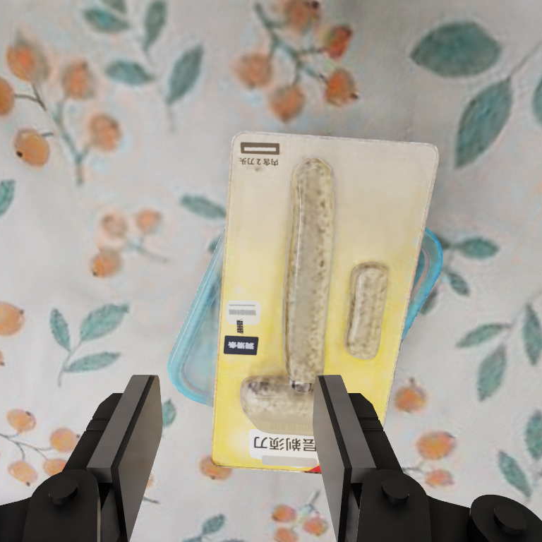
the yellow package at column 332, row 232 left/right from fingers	0.04 m right
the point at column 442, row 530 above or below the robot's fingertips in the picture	below
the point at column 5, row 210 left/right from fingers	0.15 m left
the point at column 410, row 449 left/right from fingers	0.12 m right
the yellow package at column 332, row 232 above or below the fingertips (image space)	above
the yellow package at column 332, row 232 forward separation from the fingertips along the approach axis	0.09 m
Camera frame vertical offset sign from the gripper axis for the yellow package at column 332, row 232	up
